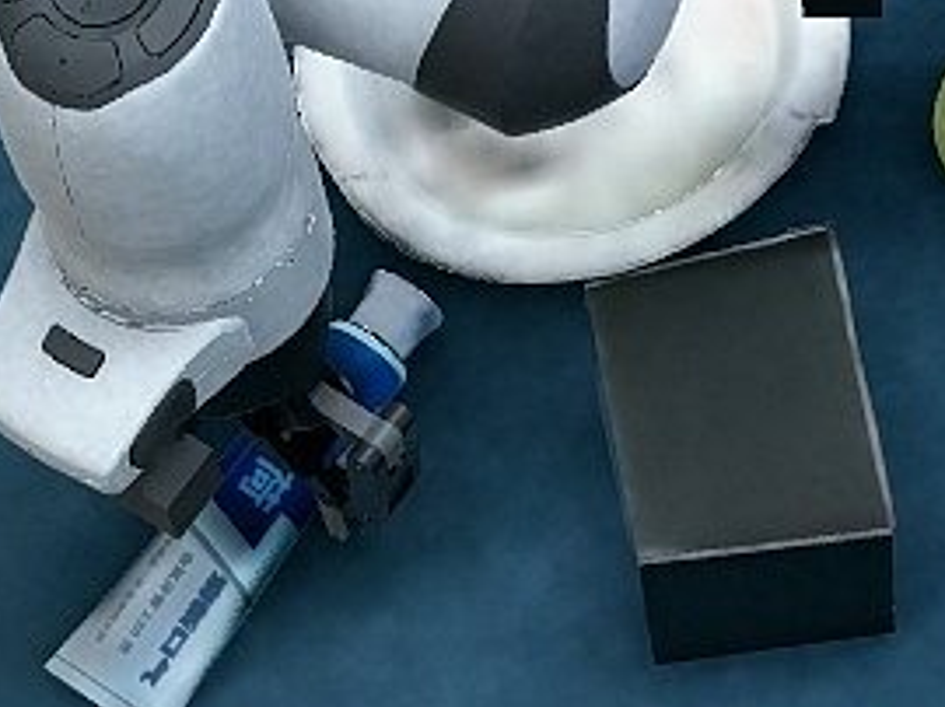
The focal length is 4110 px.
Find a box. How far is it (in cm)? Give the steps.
Location: (761, 505)
Edges: (705, 256), (785, 647)
Apparent span = sqrt((785 - 705)^2 + (647 - 256)^2) = 399 px
Actual span: about 14.1 cm
Depth = focal length * actual span / apparent span = 4110 * 14.1 / 399 = 145.2 cm
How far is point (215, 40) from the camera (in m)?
1.155
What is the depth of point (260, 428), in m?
1.379
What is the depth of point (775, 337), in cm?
137.6
